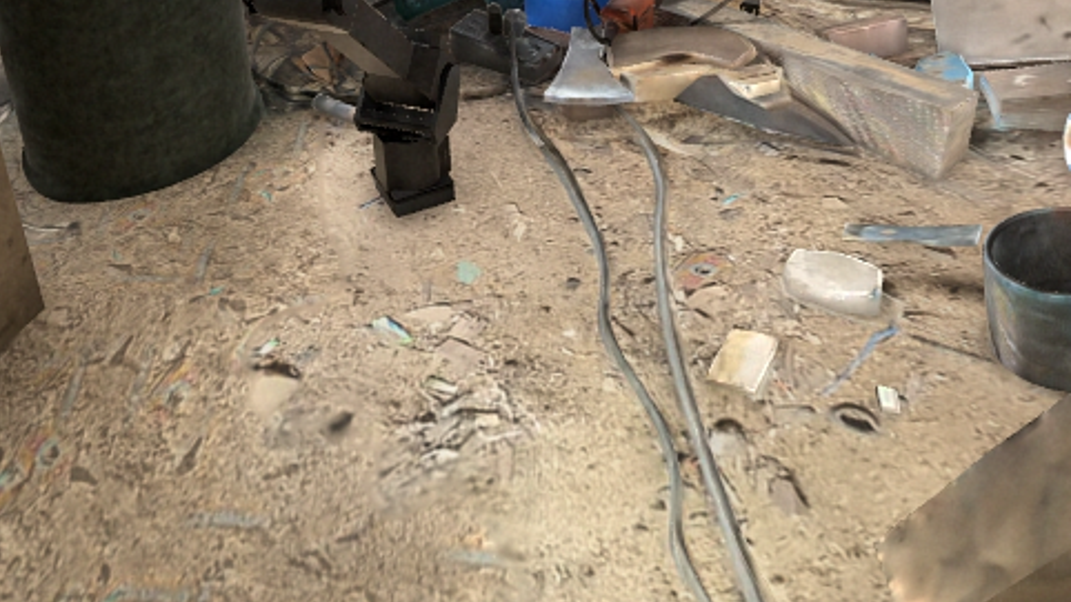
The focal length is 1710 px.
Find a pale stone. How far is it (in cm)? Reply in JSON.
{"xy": [807, 281], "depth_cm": 148.9}
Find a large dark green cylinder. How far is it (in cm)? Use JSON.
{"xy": [105, 1], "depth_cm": 156.4}
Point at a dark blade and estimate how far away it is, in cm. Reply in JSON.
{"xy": [796, 116], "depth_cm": 168.0}
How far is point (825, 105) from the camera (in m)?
1.682
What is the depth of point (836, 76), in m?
1.659
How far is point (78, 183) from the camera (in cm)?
173.4
